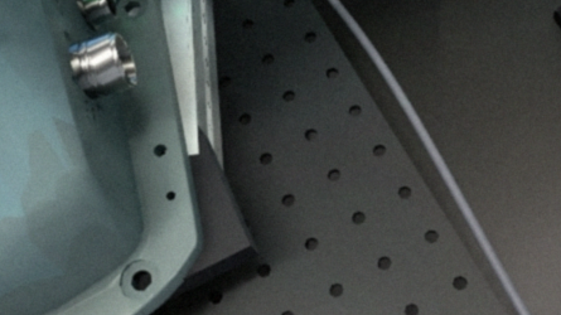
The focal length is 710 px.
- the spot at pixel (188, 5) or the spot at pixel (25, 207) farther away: the spot at pixel (188, 5)
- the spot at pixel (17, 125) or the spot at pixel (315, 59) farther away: the spot at pixel (315, 59)
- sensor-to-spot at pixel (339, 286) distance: 13.1 in
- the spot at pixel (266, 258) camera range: 13.4 in
